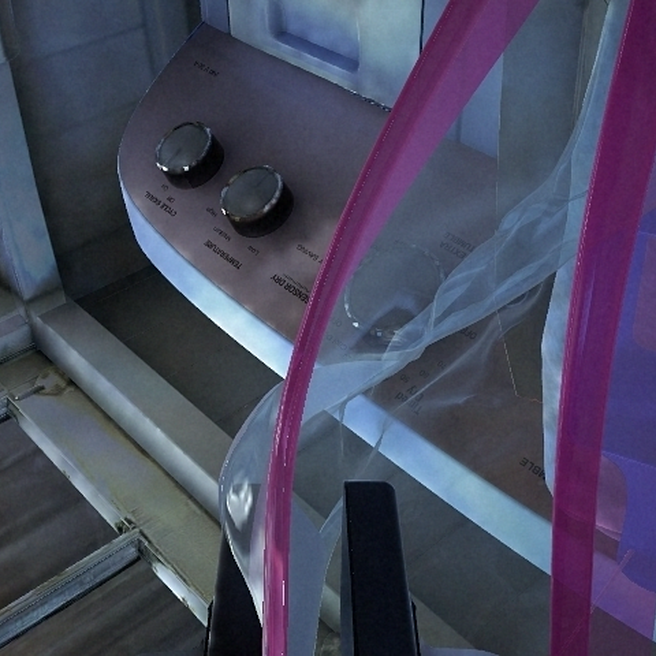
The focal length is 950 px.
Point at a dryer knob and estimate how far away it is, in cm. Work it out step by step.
Position in the image: (253, 212)
Edges: (228, 220), (285, 182)
Size in the image = √((285 - 228)² + (220 - 182)²) = 69 px
Real size ≈ 5.0 cm
Distance from the camera = focal length × real size / size in the image = 950 × 5.0 / 69 = 68.8 cm
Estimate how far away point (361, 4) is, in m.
0.687
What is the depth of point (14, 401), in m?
0.997
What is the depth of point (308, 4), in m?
0.740
